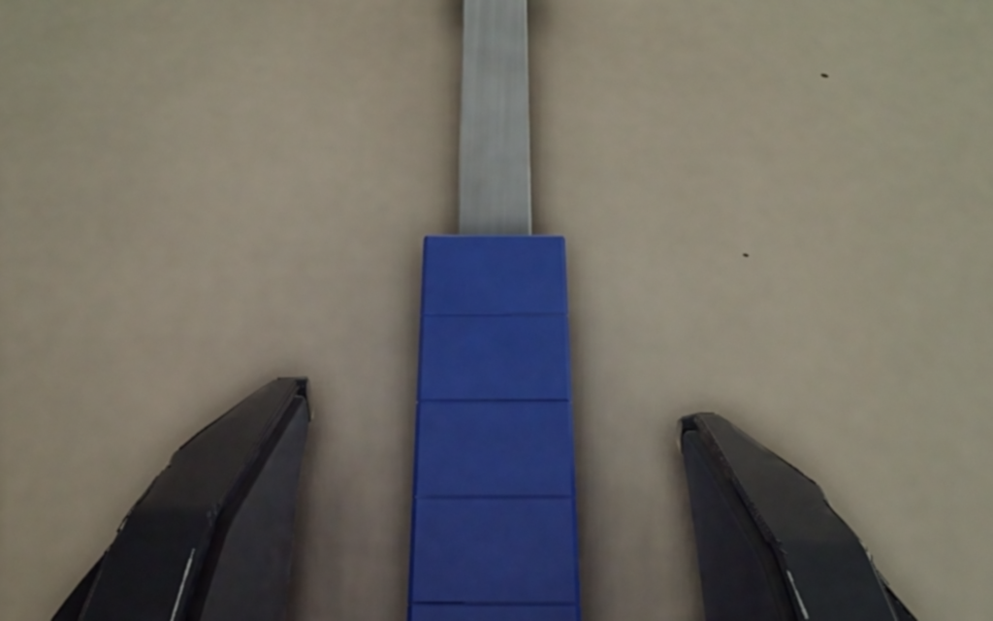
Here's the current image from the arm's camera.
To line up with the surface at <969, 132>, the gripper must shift right.
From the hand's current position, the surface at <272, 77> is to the left.
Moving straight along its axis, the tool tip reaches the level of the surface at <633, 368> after 0.01 m.
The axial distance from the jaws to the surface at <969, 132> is 0.05 m.
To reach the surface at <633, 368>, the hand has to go right.
